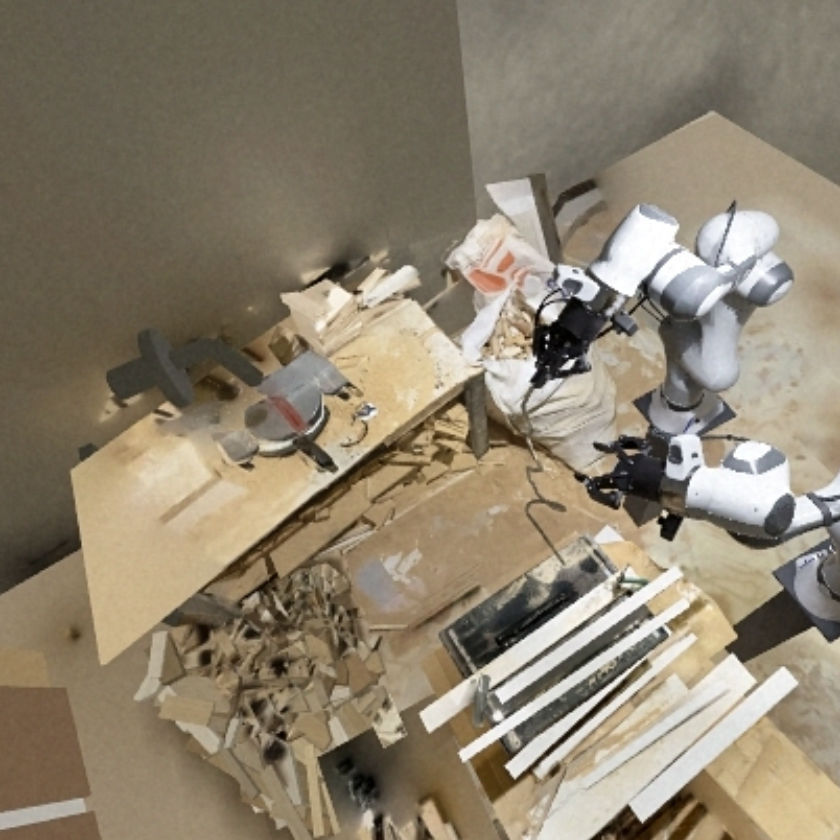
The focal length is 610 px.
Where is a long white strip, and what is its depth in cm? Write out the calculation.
Pixel: (638, 602)
Edge pixels: (499, 697), (678, 570)
Apparent size = √((678 − 499)² + (697 − 570)²) = 219 px
Actual size ≈ 56.8 cm
Depth = focal length × actual size / apparent size = 610 × 56.8 / 219 = 158.2 cm
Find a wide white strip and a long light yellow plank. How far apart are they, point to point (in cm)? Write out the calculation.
Wide white strip: at (740, 724), depth ≈ 161.2 cm
Long light yellow plank: at (788, 780), depth ≈ 155.0 cm
Difference across the image ≈ 14.3 cm
Depth difference = 161.2 − 155.0 = 6.2 cm
Distance = √(difference across the image² + depth difference²) = √(14.3² + 6.2²) = 15.6 cm
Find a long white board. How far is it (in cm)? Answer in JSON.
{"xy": [594, 598], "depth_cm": 160.1}
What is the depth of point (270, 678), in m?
2.17
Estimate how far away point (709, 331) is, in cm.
148.2
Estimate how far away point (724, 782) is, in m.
1.56
